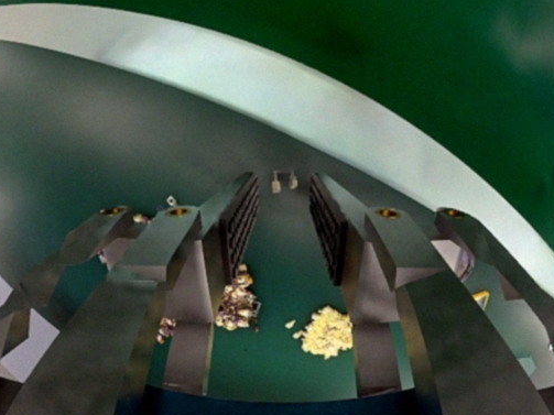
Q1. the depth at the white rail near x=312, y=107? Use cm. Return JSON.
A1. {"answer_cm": 13.5}

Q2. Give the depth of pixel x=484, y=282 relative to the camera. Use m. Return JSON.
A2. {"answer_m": 0.165}

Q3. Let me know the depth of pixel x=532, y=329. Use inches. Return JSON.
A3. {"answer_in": 7.5}

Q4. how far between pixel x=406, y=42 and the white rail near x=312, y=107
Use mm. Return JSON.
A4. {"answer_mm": 94}

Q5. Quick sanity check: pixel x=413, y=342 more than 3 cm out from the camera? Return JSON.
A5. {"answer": false}

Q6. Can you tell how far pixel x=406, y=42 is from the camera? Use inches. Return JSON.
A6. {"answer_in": 5.4}

